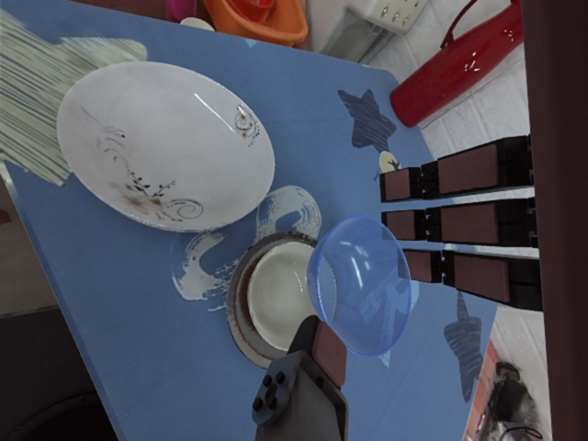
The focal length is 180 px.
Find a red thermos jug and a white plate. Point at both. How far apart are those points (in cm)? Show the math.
Red thermos jug: at (441, 76), depth ≈ 43.5 cm
White plate: at (141, 151), depth ≈ 17.7 cm
Offset across the image ≈ 56.5 cm
Depth offset = 43.5 − 17.7 = 25.8 cm
Distance = √(offset across the image² + depth offset²) = √(56.5² + 25.8²) = 62.1 cm
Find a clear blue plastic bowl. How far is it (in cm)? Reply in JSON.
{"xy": [365, 258], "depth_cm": 17.9}
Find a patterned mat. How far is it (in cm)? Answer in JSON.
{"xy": [482, 435], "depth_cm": 51.6}
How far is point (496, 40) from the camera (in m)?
0.371
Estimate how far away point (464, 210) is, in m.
0.123
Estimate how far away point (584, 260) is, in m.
0.010
